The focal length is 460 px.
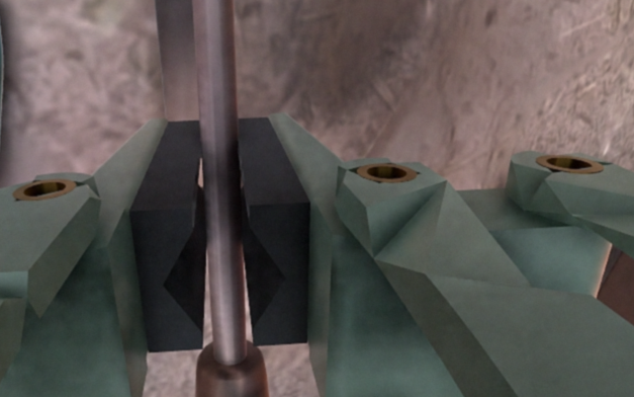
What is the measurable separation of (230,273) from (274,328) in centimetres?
3.1

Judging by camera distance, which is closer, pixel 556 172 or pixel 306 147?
pixel 556 172

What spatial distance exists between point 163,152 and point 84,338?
38 millimetres

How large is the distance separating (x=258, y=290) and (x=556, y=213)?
3.8 cm

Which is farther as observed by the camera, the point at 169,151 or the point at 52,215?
the point at 169,151

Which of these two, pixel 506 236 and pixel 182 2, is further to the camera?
pixel 182 2

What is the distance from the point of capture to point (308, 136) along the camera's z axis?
82 millimetres

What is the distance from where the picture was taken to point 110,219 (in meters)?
0.047

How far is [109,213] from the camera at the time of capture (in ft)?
0.159

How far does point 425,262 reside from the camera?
1.28 inches

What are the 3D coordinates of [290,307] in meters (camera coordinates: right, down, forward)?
(-0.004, 0.015, 0.061)

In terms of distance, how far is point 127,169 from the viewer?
6.3 cm

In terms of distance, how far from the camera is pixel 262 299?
6.3cm

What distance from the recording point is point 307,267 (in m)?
0.060

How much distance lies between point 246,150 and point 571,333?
5.8 cm

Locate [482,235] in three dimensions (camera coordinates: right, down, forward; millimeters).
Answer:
(13, 3, 39)

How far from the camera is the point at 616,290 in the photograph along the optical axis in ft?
1.861

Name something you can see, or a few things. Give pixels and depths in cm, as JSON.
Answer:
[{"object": "long screwdriver", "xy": [221, 377], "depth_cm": 9.4}]
